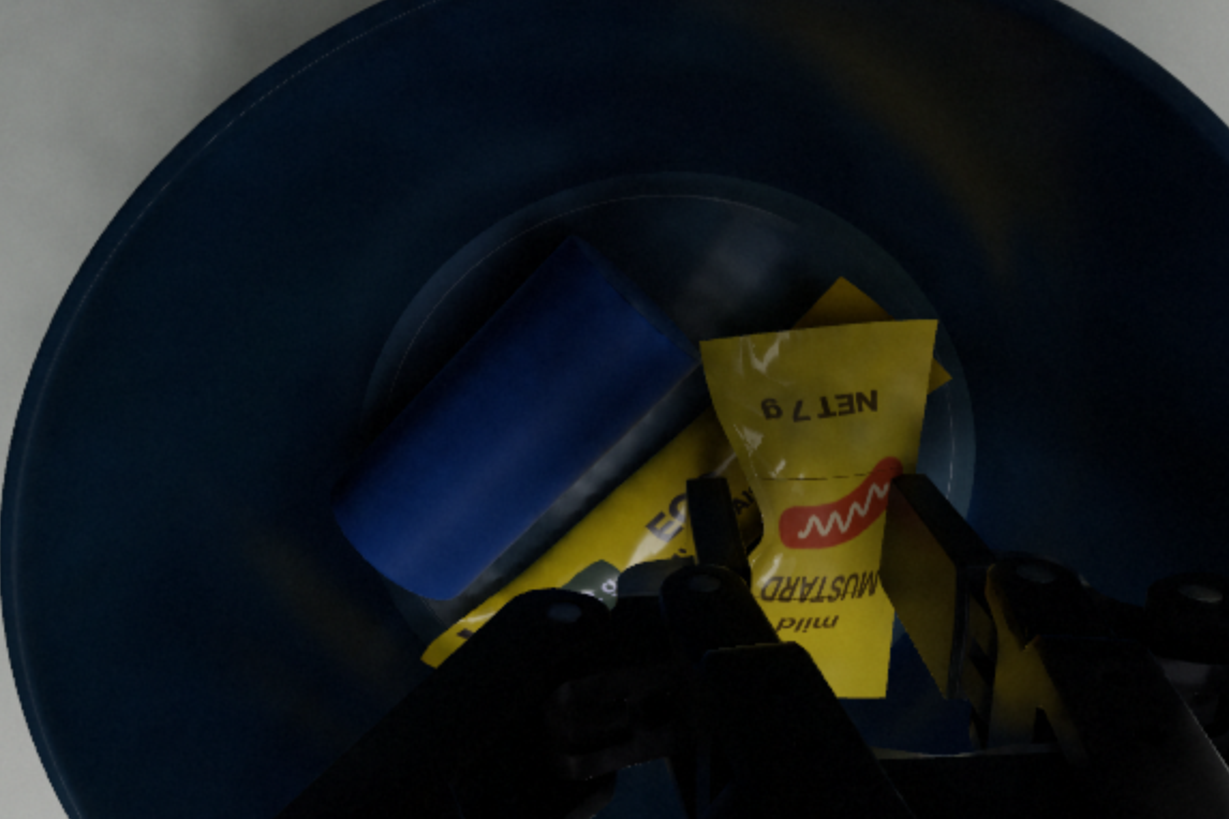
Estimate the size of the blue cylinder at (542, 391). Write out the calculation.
Real span ≈ 6.2 cm
Edges: (371, 563), (643, 291)
Span in pixels = √((643 - 371)² + (563 - 291)²) = 385 px
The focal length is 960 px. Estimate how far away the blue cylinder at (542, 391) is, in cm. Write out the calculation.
Depth = focal length × real span / span in pixels = 960 × 6.2 / 385 = 15.5 cm
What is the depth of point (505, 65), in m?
0.114
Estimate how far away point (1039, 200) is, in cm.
13.1
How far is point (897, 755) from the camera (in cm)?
9.7
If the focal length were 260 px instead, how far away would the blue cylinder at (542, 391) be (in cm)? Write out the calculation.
Depth = focal length × real span / span in pixels = 260 × 6.2 / 385 = 4.2 cm
